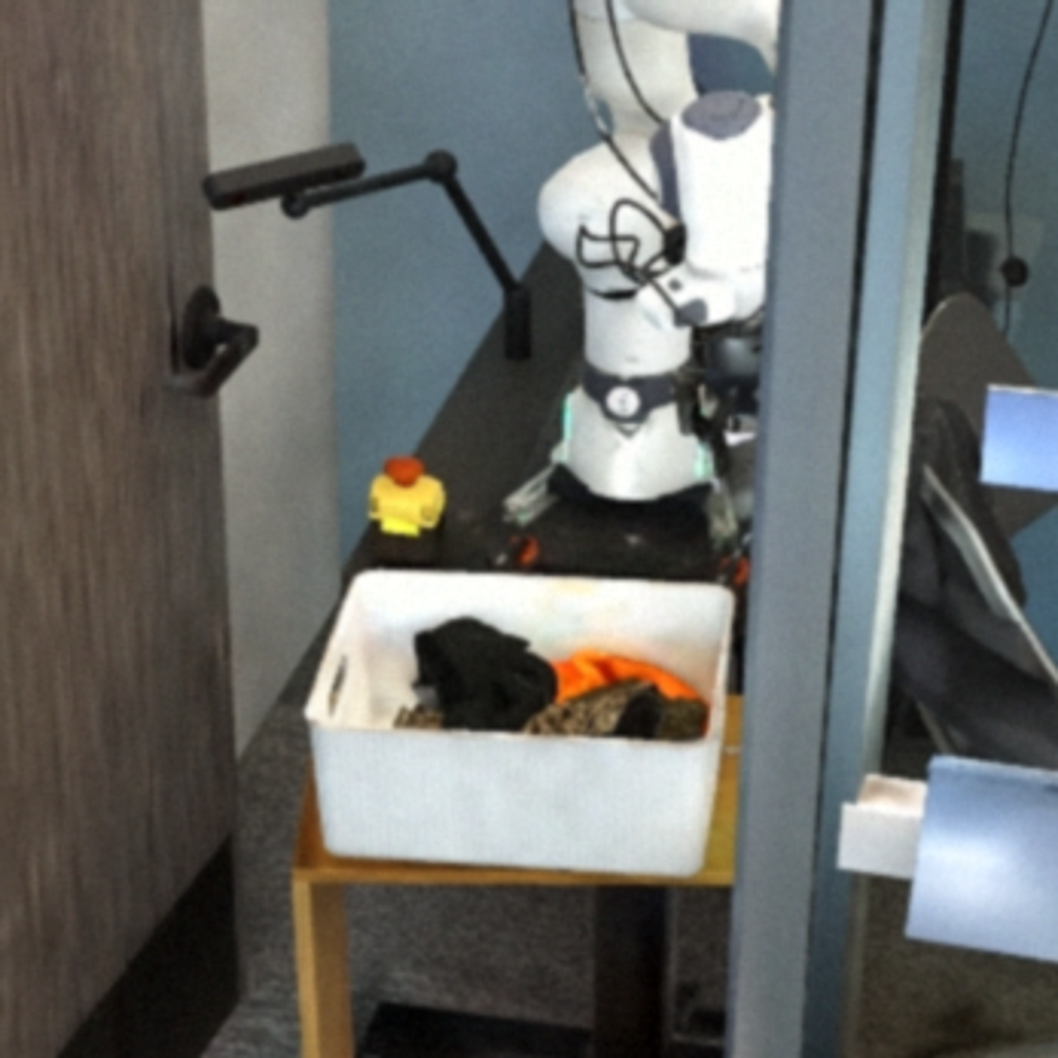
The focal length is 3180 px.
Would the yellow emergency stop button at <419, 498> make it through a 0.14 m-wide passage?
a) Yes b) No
a
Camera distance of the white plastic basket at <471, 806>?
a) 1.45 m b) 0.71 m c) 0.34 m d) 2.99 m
d
